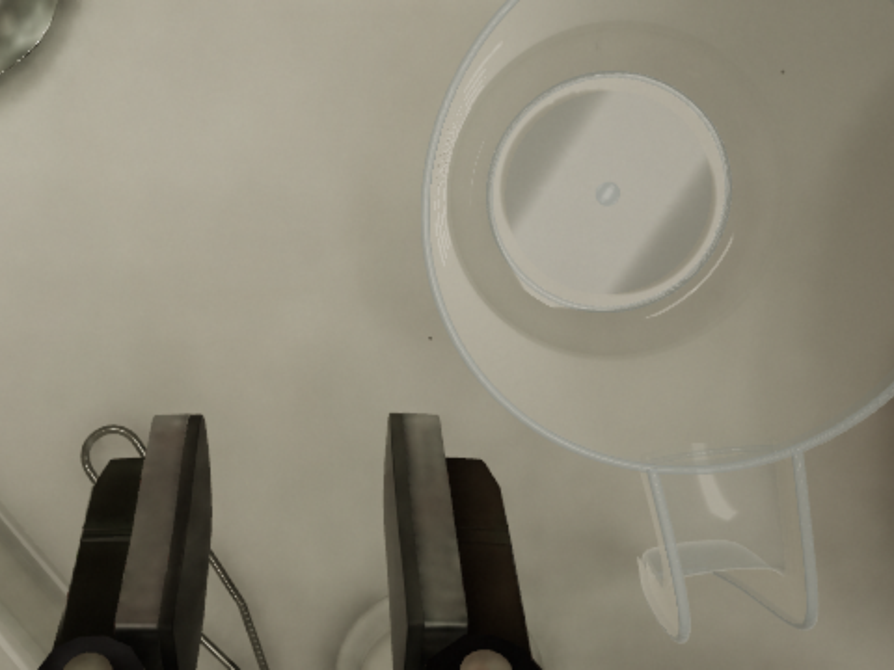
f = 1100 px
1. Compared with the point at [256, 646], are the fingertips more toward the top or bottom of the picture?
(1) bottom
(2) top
2
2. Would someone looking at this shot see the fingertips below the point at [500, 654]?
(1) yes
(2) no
2
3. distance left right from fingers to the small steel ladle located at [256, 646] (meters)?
left by 0.012 m
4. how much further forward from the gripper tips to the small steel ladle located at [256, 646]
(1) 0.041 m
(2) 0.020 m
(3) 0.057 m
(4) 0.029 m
3
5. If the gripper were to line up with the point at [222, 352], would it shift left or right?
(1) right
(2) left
2
